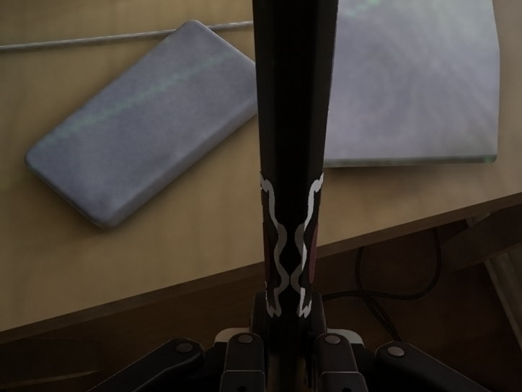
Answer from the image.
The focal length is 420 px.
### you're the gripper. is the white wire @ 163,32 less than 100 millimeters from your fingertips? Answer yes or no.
No

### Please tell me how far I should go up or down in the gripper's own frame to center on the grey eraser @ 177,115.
The gripper should go 8.2 centimeters up.

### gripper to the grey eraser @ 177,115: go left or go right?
Left for the grey eraser @ 177,115.

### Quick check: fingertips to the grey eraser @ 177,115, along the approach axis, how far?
Roughly 3.5 centimeters.

